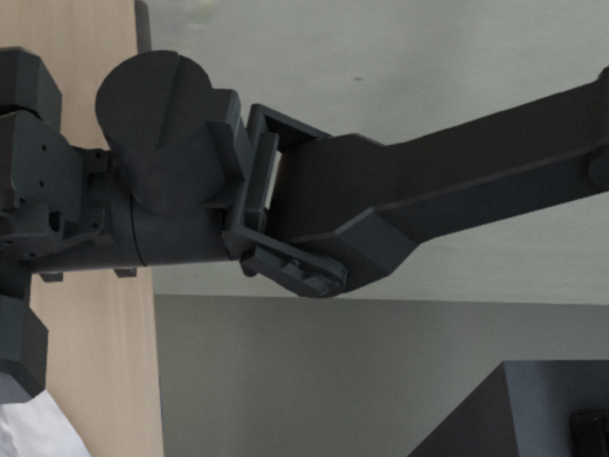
The spot at pixel column 116, row 385 vs the spot at pixel column 588, row 139: is the first one farther from the camera? Answer: Yes.
Compared with the spot at pixel column 131, row 177, is the spot at pixel column 70, row 300 closer to the camera? Answer: No.
How far does the spot at pixel column 188, row 170 lie from the point of view of this shot? Answer: Approximately 807mm.
